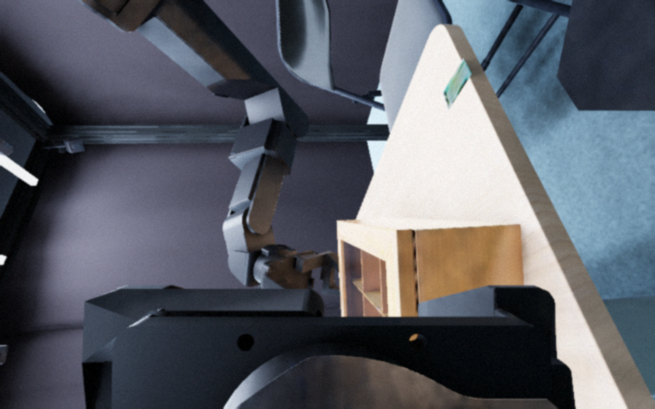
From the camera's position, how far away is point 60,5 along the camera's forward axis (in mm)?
1310

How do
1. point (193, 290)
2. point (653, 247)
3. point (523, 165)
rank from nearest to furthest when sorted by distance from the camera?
point (193, 290) < point (523, 165) < point (653, 247)

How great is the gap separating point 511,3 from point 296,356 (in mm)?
1326

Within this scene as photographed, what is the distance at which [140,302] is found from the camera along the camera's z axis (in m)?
0.091

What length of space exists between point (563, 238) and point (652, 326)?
5.85 inches

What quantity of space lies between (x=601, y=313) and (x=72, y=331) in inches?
82.65

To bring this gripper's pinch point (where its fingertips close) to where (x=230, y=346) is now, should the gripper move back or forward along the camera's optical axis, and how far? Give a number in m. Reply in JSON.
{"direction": "back", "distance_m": 0.101}

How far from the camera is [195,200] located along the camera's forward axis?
5.965 feet

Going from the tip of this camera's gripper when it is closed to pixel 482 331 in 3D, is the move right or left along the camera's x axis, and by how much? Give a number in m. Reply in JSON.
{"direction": "right", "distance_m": 0.035}

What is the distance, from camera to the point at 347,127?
1.998 metres

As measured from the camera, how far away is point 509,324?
7.1 cm

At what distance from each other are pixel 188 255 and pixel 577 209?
67.24 inches

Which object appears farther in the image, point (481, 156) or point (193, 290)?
point (481, 156)

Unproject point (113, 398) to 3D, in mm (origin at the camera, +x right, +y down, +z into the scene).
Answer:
(-50, 45, 70)

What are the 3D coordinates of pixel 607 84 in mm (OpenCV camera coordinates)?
(454, -194, 489)

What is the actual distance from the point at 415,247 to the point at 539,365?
0.396ft

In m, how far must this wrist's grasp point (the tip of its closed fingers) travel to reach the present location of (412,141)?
0.261

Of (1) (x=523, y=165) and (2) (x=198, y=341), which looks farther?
(1) (x=523, y=165)

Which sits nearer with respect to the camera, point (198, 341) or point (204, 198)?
point (198, 341)

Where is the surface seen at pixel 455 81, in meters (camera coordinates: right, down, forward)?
(0.114, -0.110, 0.269)

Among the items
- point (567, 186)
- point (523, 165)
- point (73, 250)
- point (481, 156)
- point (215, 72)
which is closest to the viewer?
point (523, 165)

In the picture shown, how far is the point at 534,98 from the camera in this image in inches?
36.46

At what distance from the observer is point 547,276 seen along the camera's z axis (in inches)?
7.14

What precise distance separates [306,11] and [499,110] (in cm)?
85.9

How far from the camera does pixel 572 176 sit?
2.659 feet

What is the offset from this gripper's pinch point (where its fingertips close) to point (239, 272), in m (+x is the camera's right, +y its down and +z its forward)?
(-0.139, 0.043, 0.301)

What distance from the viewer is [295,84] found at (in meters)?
1.826
